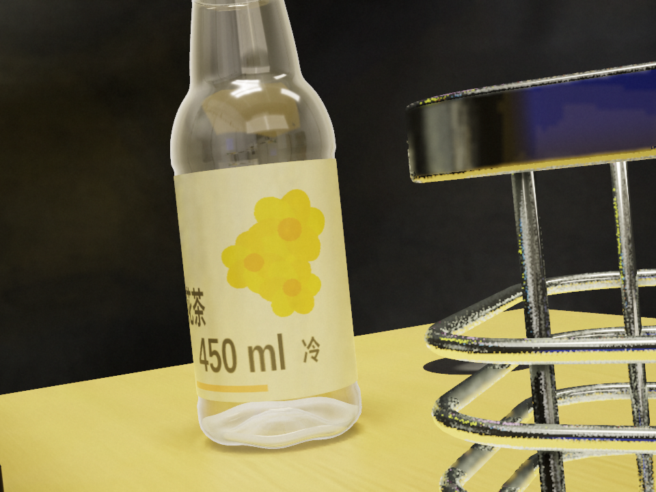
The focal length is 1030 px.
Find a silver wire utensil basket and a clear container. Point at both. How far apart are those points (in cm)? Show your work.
Silver wire utensil basket: at (563, 129), depth ~ 11.4 cm
Clear container: at (228, 178), depth ~ 37.3 cm
Offset in the image plane ~ 3.7 cm
Depth offset = 37.3 - 11.4 = 25.9 cm
Straight-line distance = sqrt(offset in the image plane**2 + depth offset**2) = sqrt(3.7**2 + 25.9**2) = 26.2 cm
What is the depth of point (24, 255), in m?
0.75
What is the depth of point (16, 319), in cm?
76.3
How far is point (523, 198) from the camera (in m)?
0.12
